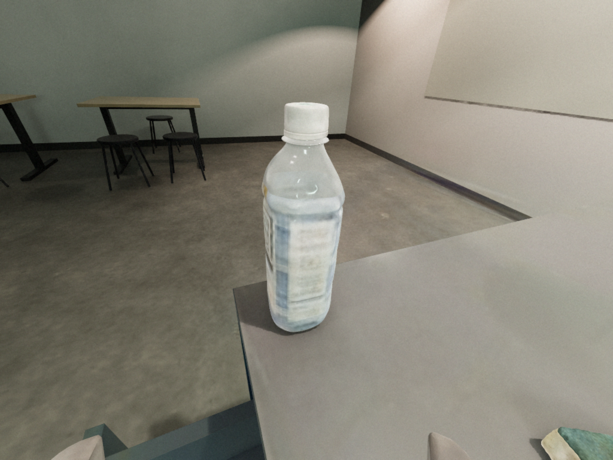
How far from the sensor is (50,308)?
125.5 cm

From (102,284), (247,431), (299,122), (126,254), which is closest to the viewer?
(299,122)

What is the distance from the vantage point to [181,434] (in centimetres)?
29.6

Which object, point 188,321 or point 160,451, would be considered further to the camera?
point 188,321

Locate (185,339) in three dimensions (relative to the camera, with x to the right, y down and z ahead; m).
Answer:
(-0.570, 0.514, 1.148)

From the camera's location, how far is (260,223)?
2060 millimetres

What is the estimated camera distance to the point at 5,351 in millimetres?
1058

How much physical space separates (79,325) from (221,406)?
83.9 cm

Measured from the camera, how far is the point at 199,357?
3.537 ft

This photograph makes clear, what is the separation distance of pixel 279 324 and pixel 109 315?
1437 mm

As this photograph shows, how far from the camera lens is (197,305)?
1.316 meters

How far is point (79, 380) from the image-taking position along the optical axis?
38.49 inches

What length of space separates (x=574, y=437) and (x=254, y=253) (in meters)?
1.644

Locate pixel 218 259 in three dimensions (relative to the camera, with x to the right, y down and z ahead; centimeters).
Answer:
(-58.9, 19.9, 163.9)

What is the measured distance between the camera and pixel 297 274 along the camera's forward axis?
197 mm

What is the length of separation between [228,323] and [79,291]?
878mm

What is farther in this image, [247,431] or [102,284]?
[102,284]
